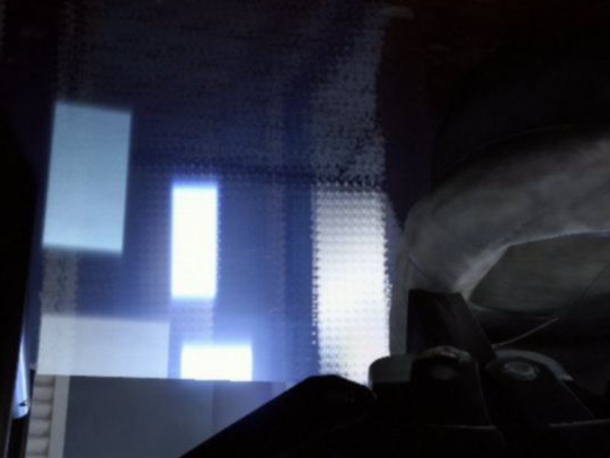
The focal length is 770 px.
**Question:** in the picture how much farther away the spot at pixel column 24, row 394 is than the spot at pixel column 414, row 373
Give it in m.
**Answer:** 0.248 m.

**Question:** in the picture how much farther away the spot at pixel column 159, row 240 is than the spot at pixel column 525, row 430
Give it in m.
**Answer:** 0.137 m.

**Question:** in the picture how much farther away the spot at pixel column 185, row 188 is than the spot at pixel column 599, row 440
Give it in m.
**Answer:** 0.108 m.

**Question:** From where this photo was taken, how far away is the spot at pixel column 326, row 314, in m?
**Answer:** 0.348 m.

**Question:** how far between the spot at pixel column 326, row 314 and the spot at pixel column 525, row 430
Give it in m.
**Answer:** 0.238 m.

